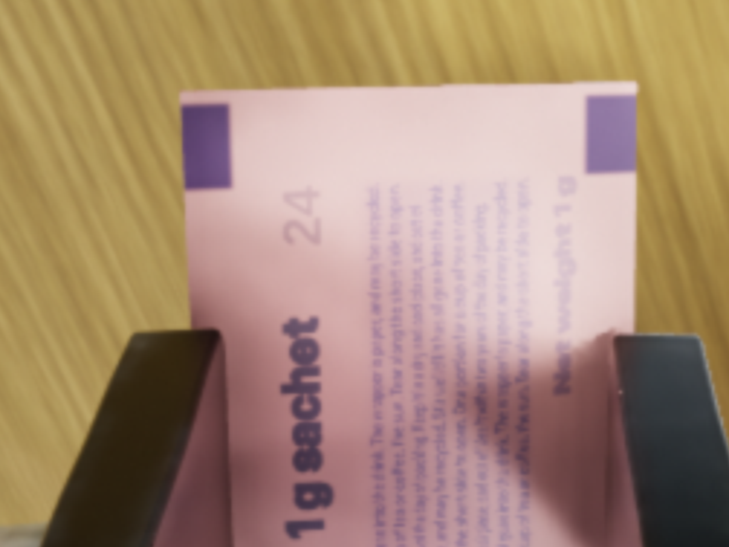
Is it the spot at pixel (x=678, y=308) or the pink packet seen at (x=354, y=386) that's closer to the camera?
The pink packet seen at (x=354, y=386)
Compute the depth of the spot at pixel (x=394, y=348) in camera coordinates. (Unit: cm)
14.4 cm
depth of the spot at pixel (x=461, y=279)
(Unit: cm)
14.3 cm
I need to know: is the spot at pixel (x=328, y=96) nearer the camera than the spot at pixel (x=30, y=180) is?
Yes
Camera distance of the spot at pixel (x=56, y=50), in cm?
30.1 cm
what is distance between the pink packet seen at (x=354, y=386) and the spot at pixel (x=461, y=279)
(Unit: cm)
1.2 cm
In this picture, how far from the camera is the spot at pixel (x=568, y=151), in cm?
14.0 cm
